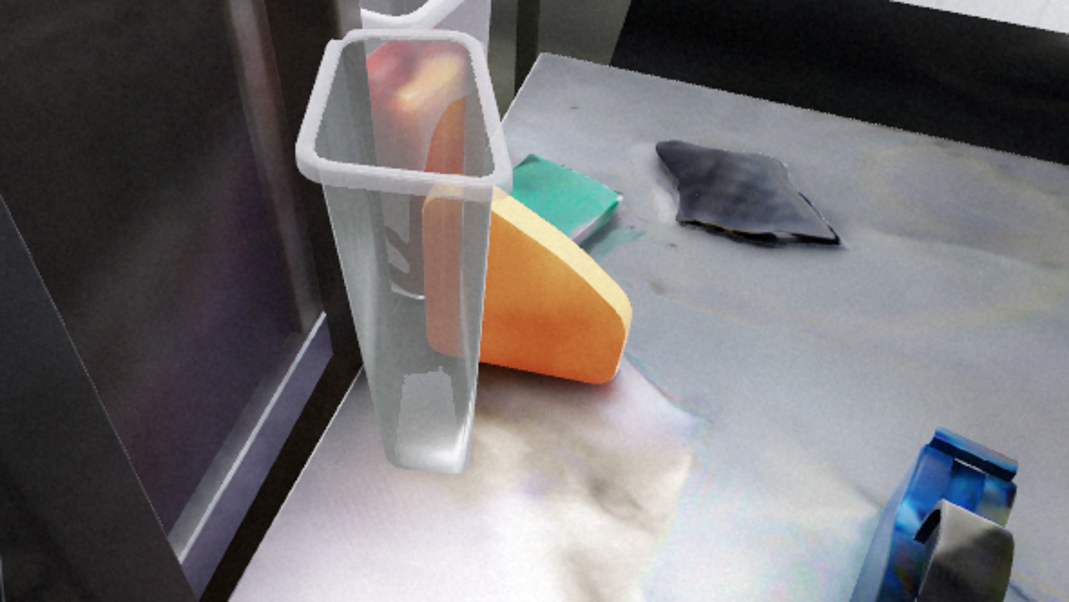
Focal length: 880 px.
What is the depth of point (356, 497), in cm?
52.6
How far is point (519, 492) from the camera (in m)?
0.543
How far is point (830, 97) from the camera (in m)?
2.231
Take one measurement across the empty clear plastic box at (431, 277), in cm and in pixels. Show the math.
True size: about 22.8 cm
Opposite edges: (371, 29), (471, 439)
Size in pixels = sqrt((471 - 371)^2 + (439 - 29)^2) = 422 px
